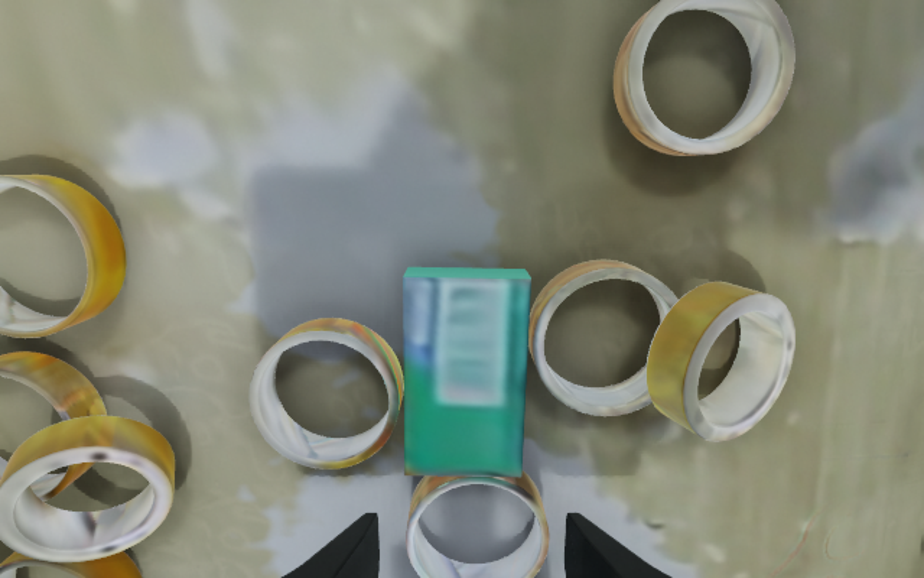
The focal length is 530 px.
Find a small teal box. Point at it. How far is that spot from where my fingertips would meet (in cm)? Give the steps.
Where the fingertips would meet: at (471, 536), depth ≈ 12.1 cm
Small teal box: at (493, 322), depth ≈ 12.1 cm
Forward = object depth − fingertip depth = 12.1 − 12.1 = 0.0 cm
Right of the fingertips ≈ 0.5 cm
Down from the fingertips ≈ -4.9 cm
Straight-line distance = √(forward² + right² + down²) = √(0.0² + 0.5² + (-4.9)²) = 4.9 cm
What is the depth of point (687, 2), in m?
0.110
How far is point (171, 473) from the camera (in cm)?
13.3
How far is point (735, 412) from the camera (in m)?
0.126
